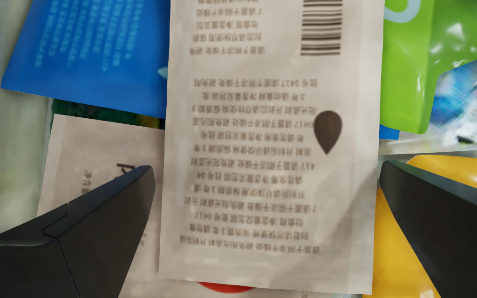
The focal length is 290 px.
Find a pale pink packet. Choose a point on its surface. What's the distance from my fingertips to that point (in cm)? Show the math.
Where the fingertips would meet: pixel (266, 175), depth ≈ 11.2 cm
Pale pink packet: pixel (297, 167), depth ≈ 10.8 cm
Ahead = object depth − fingertip depth = 10.8 − 11.2 = -0.4 cm
Right of the fingertips ≈ 1.1 cm
Down from the fingertips ≈ -0.3 cm
Total distance = √(ahead² + right² + down²) = √((-0.4)² + 1.1² + (-0.3)²) = 1.2 cm
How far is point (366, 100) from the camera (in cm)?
10.9
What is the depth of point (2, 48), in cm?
13.6
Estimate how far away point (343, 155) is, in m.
0.106
